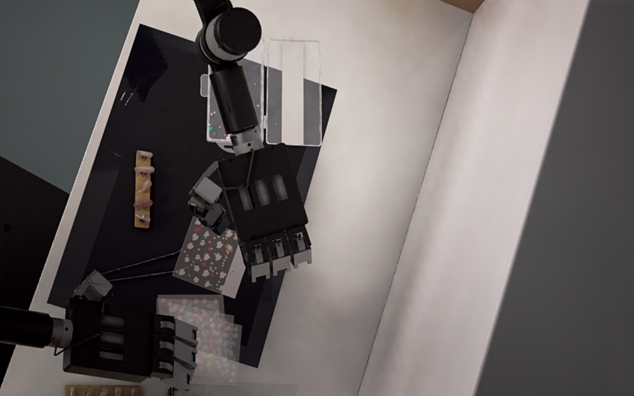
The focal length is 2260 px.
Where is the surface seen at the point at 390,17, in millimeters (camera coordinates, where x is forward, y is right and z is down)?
(3550, 116, -284)

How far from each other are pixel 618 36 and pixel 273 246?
2.501ft

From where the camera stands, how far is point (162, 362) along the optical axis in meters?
3.217

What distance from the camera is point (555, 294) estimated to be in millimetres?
3509

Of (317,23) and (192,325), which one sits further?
(317,23)

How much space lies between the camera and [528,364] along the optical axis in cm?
347.9

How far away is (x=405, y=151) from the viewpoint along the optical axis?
3.511 metres

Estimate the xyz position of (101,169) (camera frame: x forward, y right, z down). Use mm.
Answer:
(3418, -325, -44)

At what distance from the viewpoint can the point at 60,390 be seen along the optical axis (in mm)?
3341

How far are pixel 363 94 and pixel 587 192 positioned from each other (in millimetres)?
386

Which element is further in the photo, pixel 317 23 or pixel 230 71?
pixel 317 23

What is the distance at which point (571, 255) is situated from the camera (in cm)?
352.6

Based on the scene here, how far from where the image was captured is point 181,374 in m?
3.250

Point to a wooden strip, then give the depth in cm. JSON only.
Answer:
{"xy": [144, 213], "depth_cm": 341.2}

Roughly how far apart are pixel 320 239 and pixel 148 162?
288 mm

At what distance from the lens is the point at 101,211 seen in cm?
340.5

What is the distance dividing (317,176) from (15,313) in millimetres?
572
